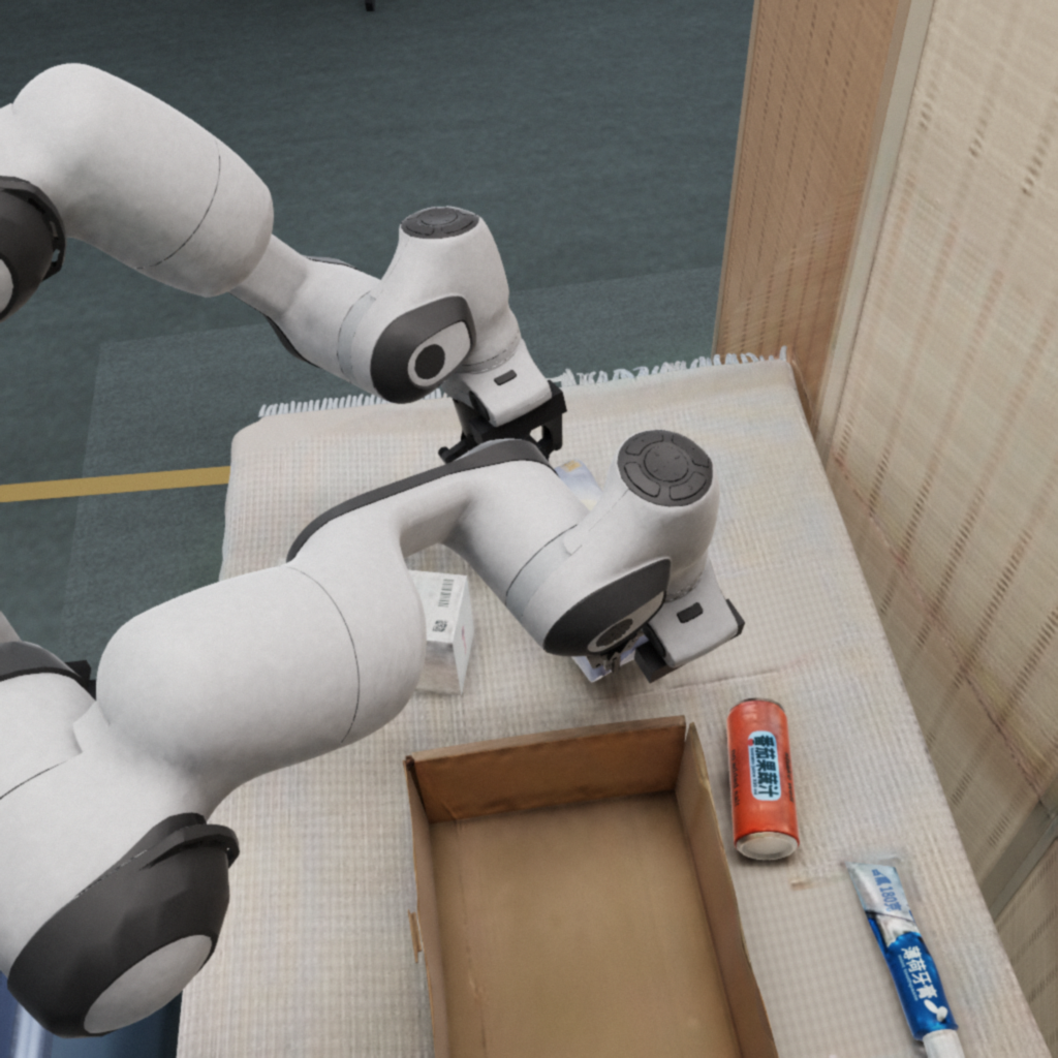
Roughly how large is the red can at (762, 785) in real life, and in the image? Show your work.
True size: about 15.1 cm
Endpoints: (755, 697), (768, 859)
Size in the image = sqrt((768 - 755)^2 + (859 - 697)^2) = 163 px
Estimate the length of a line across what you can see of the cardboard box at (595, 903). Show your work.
True size: about 27.2 cm
Endpoints: (410, 930), (733, 884)
Size in the image = sqrt((733 - 410)^2 + (930 - 884)^2) = 326 px
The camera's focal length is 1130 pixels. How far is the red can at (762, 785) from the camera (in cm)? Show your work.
Distance = focal length * true size / size in the image = 1130 * 15.1 / 163 = 104.7 cm
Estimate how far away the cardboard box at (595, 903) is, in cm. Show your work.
Distance = focal length * true size / size in the image = 1130 * 27.2 / 326 = 94.3 cm
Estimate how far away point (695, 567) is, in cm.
88.2
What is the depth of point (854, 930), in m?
1.007
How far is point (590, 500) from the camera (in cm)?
115.3
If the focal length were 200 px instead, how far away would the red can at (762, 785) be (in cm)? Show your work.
Distance = focal length * true size / size in the image = 200 * 15.1 / 163 = 18.5 cm
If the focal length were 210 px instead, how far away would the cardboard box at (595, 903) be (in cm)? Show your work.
Distance = focal length * true size / size in the image = 210 * 27.2 / 326 = 17.5 cm
